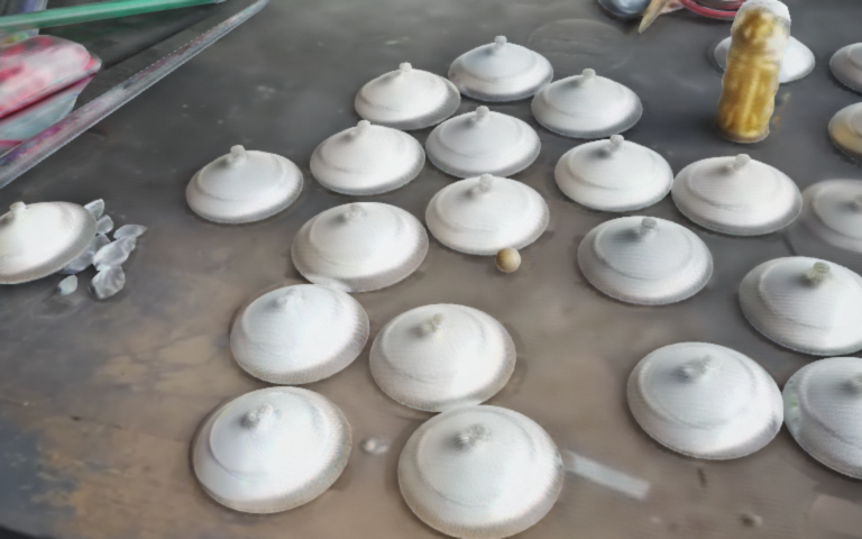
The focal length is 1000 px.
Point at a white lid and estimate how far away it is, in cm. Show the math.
Position in the image: (361, 252)
Endpoints: (291, 247), (427, 247)
Size in the image = 427 - 291 = 136 px
Real size ≈ 3.2 cm
Depth = focal length × real size / size in the image = 1000 × 3.2 / 136 = 23.5 cm
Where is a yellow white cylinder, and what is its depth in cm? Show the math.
Position in the image: (752, 25)
Endpoints: (726, 65), (778, 75)
Size in the image = √((778 - 726)² + (75 - 65)²) = 53 px
Real size ≈ 1.3 cm
Depth = focal length × real size / size in the image = 1000 × 1.3 / 53 = 24.5 cm
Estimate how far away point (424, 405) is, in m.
0.195
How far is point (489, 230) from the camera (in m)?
0.231
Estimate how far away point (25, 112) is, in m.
0.283
